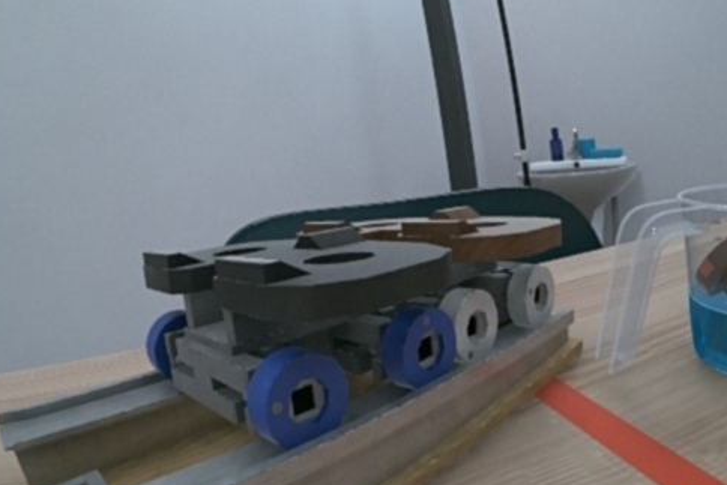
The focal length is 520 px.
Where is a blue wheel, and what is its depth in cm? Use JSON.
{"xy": [284, 388], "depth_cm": 15.0}
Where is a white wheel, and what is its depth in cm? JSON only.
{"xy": [536, 305], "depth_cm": 25.4}
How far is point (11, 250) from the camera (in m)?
0.90
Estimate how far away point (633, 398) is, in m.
0.21
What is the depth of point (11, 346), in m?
0.89
